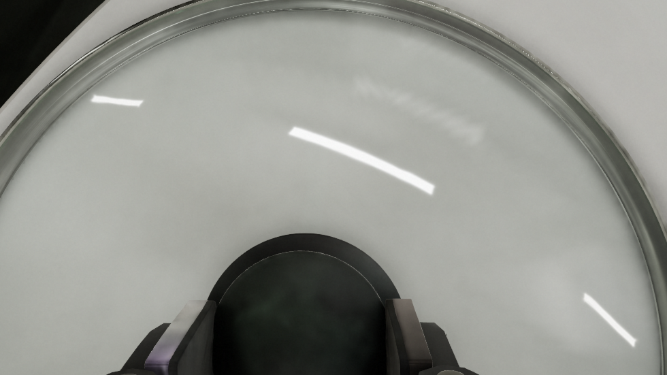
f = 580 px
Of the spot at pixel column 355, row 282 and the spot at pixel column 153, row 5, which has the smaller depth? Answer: the spot at pixel column 355, row 282
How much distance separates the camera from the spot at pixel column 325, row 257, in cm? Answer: ~14.6 cm
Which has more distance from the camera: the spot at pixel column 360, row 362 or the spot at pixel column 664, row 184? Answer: the spot at pixel column 664, row 184
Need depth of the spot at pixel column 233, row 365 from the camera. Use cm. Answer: ~13.8 cm
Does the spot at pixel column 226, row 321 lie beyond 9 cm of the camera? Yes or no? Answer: yes
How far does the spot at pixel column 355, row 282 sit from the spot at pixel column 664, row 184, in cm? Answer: ~13.1 cm
